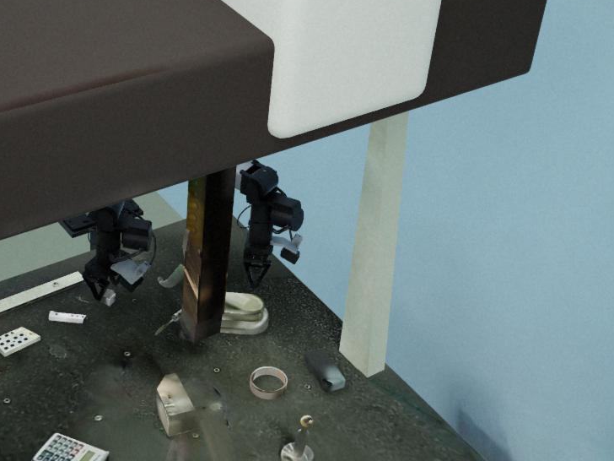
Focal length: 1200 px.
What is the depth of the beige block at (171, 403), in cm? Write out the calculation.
Physical size ≈ 12.7 cm
Edge pixels: (161, 380), (185, 432)
Apparent size = sqrt((185 - 161)^2 + (432 - 380)^2) = 57 px
Distance = focal length * physical size / apparent size = 1200 * 12.7 / 57 = 267.4 cm
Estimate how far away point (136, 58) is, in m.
1.741
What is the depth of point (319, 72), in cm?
188.6
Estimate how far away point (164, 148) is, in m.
1.808
